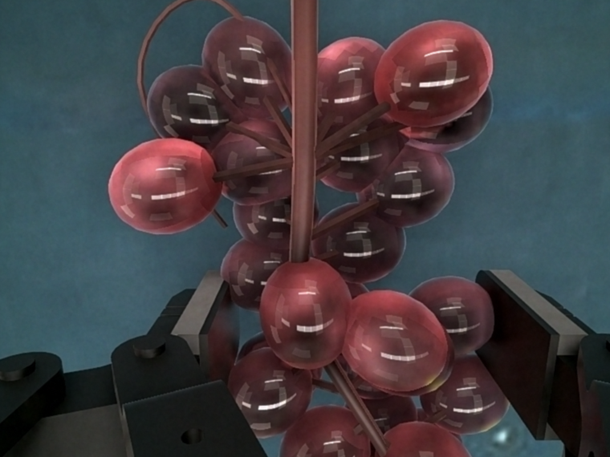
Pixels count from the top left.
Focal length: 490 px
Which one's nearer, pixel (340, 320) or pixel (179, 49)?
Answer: pixel (340, 320)
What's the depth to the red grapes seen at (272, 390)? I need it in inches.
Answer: 4.1
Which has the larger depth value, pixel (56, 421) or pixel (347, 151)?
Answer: pixel (347, 151)
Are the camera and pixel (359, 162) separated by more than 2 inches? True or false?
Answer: True.
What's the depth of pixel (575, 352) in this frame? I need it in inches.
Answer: 3.4
